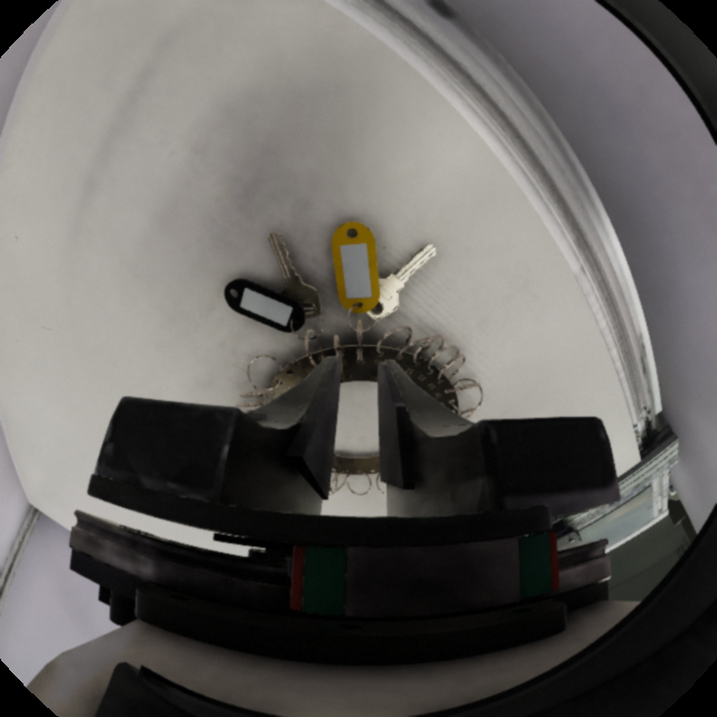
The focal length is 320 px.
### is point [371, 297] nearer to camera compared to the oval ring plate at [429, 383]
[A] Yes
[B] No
[A]

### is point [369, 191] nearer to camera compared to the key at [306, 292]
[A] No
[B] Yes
[B]

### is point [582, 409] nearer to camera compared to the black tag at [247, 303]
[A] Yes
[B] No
[B]

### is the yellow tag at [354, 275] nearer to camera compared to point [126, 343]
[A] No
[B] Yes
[B]

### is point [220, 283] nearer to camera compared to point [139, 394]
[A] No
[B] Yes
[B]

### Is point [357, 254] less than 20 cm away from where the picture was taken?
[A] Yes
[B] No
[A]

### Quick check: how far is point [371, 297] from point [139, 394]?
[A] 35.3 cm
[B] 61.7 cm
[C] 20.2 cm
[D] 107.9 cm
[C]

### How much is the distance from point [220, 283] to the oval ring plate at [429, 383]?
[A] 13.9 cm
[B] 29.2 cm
[A]

